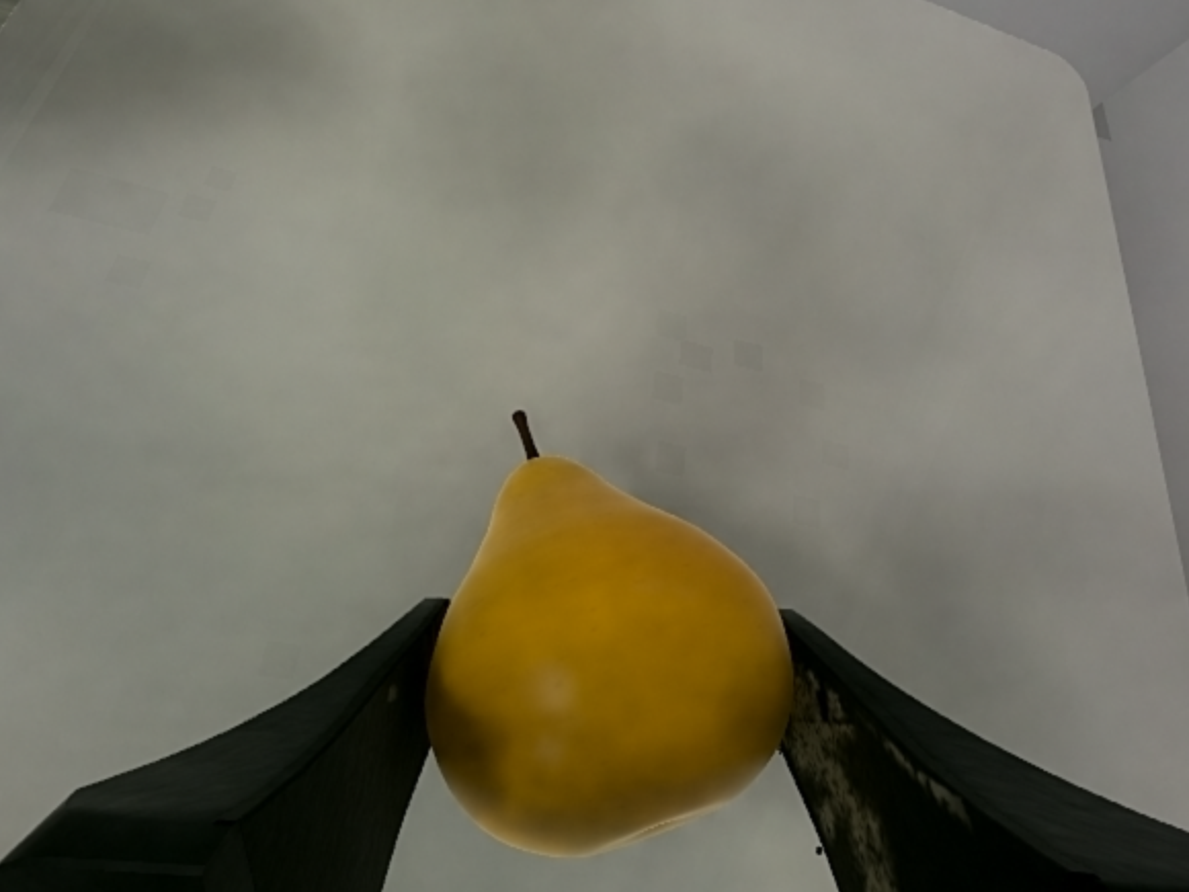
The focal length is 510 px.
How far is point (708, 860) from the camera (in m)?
0.183
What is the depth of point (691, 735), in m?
0.075
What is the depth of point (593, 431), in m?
0.217
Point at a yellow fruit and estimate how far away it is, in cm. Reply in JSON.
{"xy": [601, 610], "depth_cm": 7.9}
